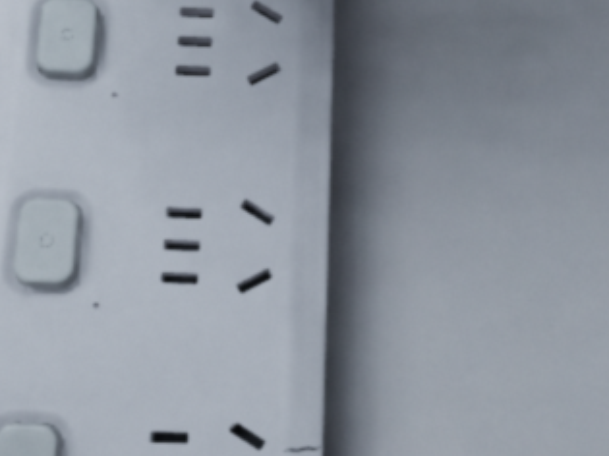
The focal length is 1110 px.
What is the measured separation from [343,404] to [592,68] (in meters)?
0.096

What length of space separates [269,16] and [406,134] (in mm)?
44

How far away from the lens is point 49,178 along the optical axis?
0.706 feet

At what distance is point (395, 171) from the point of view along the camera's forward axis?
0.247 m

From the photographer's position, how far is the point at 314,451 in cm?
20.8

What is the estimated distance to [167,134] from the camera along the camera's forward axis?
0.218m

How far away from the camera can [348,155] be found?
24.8 cm

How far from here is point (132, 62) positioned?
0.221 metres

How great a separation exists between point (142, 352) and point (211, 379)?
1.4cm

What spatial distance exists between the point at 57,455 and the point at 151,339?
26 millimetres

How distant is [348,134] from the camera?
24.9 cm

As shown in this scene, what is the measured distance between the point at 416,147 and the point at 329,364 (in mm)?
52

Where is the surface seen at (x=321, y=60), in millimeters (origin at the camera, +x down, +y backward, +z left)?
(-34, -225, -4)

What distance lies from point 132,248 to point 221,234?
0.056ft

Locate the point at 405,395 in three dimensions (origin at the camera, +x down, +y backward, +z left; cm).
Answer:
(3.5, -23.7, -2.1)

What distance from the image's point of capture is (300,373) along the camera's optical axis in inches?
8.24

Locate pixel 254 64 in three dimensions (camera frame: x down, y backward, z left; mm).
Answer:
(-33, -221, 10)

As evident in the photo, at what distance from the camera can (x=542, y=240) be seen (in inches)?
9.63
